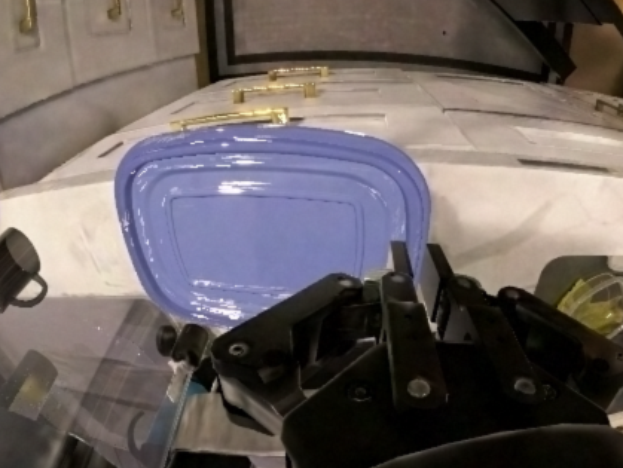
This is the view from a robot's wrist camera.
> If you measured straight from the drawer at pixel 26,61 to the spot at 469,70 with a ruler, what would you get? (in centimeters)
115.0 cm
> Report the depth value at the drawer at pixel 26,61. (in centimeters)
37.2 cm
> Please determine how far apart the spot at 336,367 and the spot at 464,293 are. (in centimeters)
29.0 cm
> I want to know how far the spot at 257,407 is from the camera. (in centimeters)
8.2 cm
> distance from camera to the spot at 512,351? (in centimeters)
7.9 cm
